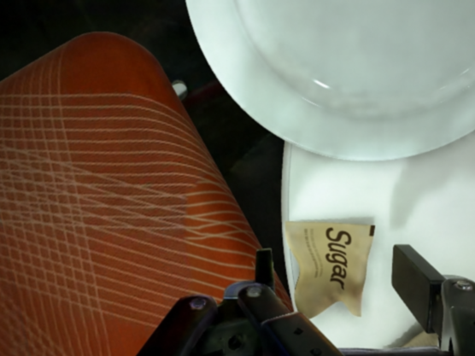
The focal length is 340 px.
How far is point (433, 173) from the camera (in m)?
0.181
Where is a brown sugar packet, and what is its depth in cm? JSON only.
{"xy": [332, 256], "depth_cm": 18.4}
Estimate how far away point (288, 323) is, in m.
0.093
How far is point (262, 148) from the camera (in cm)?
92.2
